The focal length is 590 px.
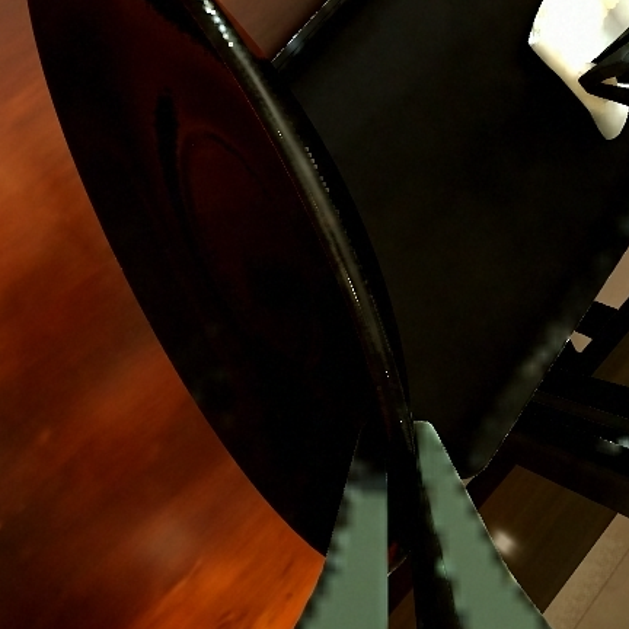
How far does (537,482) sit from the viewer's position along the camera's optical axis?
34.22 inches

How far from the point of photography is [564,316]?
46.1 centimetres

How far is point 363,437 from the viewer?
0.316 feet

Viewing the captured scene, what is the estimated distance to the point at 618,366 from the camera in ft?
3.010

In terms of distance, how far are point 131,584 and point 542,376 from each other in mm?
315

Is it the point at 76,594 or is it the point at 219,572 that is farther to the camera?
the point at 219,572

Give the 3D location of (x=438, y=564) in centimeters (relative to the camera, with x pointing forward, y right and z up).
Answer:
(7.4, 1.6, -3.2)

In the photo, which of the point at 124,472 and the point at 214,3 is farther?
the point at 124,472

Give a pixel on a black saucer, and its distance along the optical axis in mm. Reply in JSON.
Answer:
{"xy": [149, 125], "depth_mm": 162}

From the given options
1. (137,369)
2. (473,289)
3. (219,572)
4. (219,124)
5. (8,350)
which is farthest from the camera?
(473,289)

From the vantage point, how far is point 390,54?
0.371 metres

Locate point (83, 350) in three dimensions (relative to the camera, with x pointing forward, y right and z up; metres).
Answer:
(0.320, -0.121, -0.019)

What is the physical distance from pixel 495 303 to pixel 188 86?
0.352m

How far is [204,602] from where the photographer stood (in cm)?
37.0

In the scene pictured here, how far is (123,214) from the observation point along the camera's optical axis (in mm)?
194

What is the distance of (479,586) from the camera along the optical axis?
68 millimetres

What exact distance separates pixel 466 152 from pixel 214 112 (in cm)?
32.0

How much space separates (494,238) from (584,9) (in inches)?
7.13
